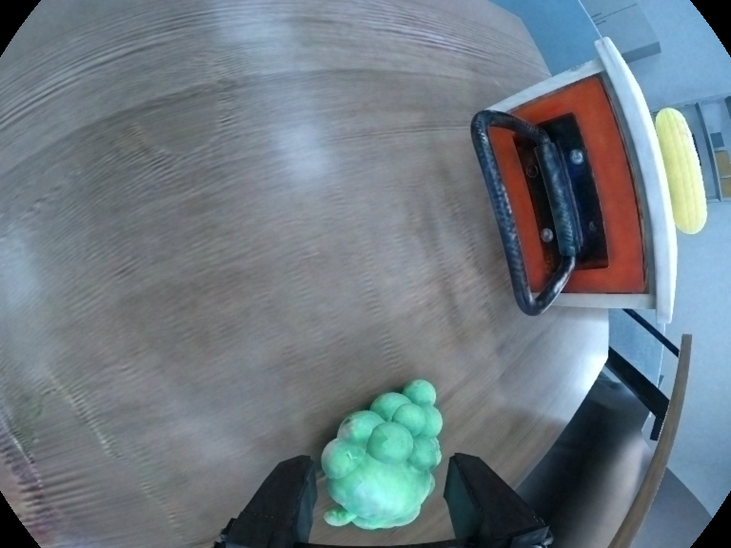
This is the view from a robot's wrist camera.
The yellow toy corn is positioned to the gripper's right.
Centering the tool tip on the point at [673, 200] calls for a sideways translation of 22.0 cm right.
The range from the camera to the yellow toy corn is 11.0 cm.
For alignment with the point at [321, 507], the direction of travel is left.
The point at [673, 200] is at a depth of 12.4 cm.
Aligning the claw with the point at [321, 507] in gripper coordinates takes 2.9 cm left and 3.9 cm down.
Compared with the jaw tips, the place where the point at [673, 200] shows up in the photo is higher.
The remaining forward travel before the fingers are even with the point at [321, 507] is 1.8 cm.
